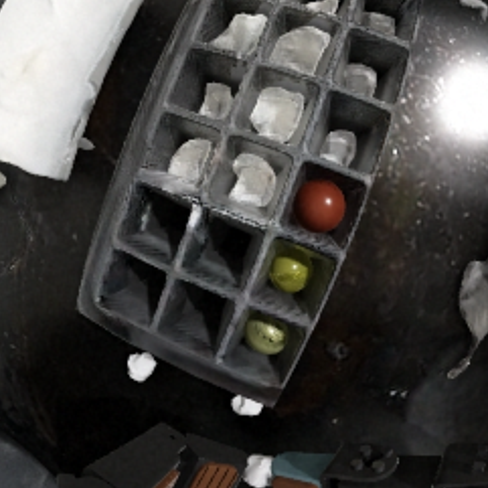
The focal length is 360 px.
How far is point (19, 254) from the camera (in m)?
0.181
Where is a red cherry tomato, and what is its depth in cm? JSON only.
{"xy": [306, 207], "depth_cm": 12.2}
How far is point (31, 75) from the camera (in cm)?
11.7
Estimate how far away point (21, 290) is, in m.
0.181
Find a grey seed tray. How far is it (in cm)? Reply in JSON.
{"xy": [189, 278], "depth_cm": 12.4}
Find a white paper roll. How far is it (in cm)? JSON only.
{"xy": [15, 75], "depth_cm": 11.5}
